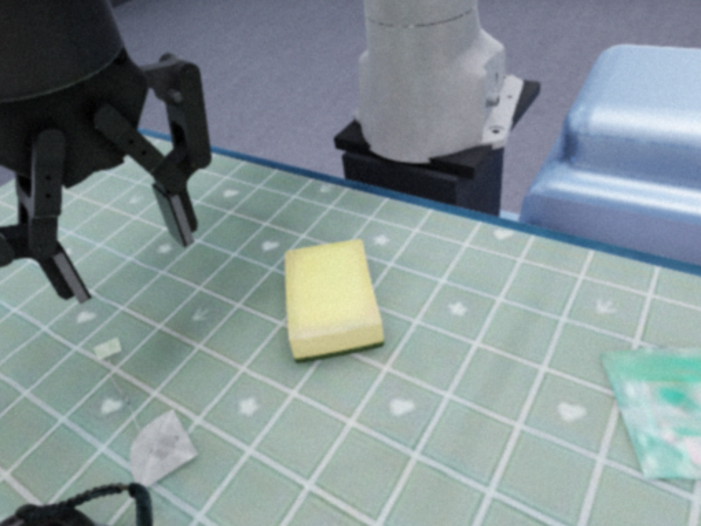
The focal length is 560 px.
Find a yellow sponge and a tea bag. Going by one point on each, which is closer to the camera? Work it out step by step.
Yellow sponge: at (326, 313), depth ≈ 41.9 cm
Tea bag: at (167, 445), depth ≈ 36.6 cm
Depths: 36.6 < 41.9
Closer: tea bag
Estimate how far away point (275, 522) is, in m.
0.334
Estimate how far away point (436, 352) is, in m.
0.412
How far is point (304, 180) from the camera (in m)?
0.616
